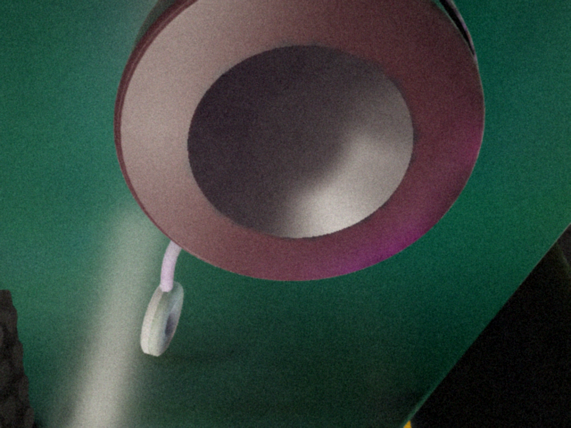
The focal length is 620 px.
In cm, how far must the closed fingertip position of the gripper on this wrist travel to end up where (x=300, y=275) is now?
3.0

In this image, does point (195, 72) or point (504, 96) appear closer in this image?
point (195, 72)

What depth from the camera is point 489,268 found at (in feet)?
0.80

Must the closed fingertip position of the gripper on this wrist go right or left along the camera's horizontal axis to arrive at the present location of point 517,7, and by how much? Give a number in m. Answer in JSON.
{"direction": "right", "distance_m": 0.063}

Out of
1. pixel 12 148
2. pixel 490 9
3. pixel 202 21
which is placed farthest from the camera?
pixel 12 148

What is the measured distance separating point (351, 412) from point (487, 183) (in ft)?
0.48

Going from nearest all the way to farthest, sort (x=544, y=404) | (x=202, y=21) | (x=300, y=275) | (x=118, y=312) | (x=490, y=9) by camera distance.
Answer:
(x=202, y=21) < (x=300, y=275) < (x=490, y=9) < (x=118, y=312) < (x=544, y=404)

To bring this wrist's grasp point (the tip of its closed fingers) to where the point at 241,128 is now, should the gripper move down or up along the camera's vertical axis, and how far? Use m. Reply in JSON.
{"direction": "up", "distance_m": 0.028}

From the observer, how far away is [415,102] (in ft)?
0.32

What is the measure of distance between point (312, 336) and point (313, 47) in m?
0.19

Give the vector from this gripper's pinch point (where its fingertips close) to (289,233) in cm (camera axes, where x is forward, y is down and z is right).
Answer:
(2.4, -1.1, -0.2)

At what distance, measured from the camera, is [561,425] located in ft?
1.19

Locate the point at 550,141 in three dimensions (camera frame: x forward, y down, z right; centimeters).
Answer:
(20.5, -2.4, 8.8)

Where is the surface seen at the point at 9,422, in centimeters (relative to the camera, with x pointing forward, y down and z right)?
(7.3, 2.4, -3.2)

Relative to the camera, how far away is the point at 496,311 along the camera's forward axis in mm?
259

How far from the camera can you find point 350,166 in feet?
0.35

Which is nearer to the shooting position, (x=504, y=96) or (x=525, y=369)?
(x=504, y=96)

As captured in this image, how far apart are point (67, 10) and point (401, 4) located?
0.395 ft

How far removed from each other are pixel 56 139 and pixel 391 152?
0.447 feet

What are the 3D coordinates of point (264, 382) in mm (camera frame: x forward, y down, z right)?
(291, 79, -10)

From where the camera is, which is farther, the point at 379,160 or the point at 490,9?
the point at 490,9

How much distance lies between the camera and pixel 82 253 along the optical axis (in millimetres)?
236

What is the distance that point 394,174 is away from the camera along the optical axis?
0.348 ft

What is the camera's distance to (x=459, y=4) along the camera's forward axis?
0.573ft

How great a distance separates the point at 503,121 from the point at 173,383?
0.617 ft

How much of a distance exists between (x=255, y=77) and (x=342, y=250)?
0.04 m

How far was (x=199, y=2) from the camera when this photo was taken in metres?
0.09
